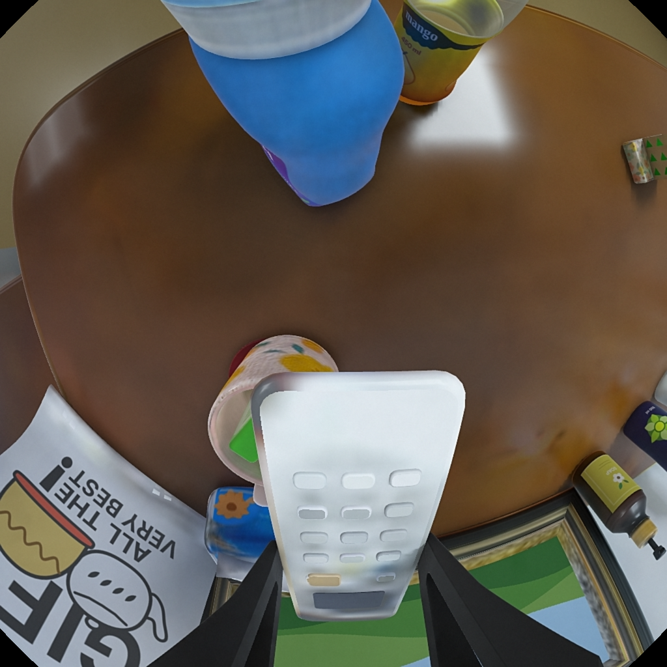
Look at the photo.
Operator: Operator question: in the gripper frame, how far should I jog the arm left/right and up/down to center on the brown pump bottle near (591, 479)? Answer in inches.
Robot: right 14.6 in; down 7.5 in
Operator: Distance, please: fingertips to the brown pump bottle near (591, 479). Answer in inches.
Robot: 17.5 in
